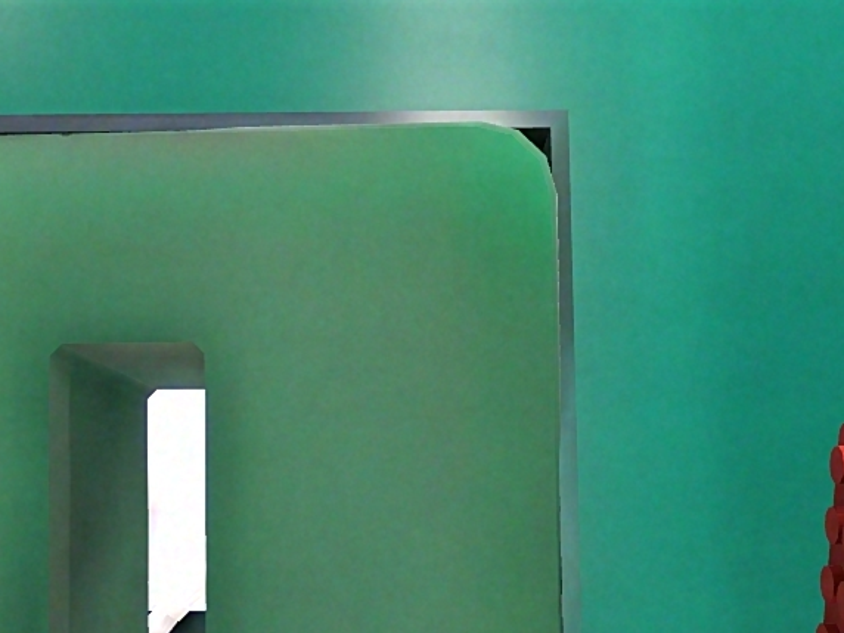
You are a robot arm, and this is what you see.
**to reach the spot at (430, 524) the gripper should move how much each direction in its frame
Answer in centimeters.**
Right: 0.5 cm, down: 1.0 cm and forward: 3.2 cm

